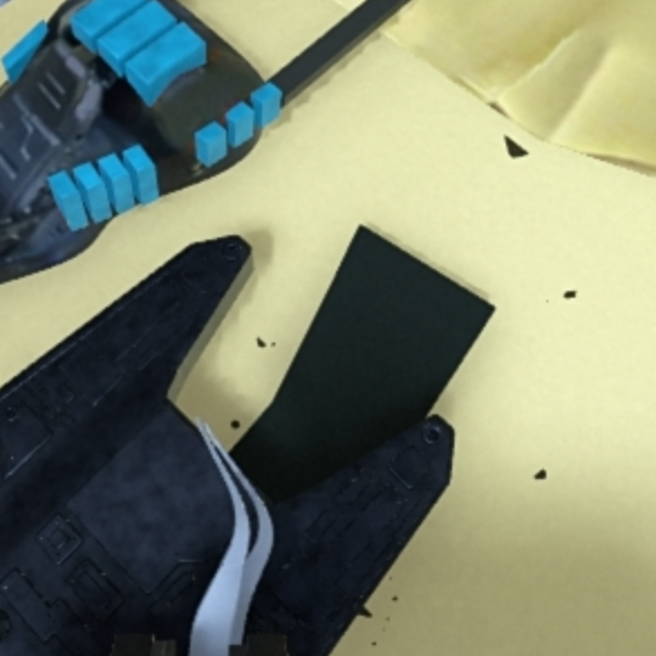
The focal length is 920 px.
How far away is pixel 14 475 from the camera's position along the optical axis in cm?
21.4

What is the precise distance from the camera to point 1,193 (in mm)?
249

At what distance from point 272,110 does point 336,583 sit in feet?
0.44

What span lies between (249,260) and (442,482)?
7.2cm

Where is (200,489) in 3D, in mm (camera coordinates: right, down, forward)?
(-30, 37, 212)

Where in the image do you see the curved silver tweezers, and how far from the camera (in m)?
[229,589], 0.170 m

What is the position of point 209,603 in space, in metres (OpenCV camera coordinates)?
(-0.022, 0.050, 0.169)

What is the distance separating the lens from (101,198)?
0.800ft

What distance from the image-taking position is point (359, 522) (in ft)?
0.70

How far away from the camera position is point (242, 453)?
24.5 centimetres

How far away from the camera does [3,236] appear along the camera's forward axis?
0.25 metres

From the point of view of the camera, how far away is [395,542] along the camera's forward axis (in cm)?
21.3

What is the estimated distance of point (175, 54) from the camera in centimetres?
24.1

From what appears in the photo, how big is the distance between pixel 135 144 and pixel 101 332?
0.06m

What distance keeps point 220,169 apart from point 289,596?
0.429 ft
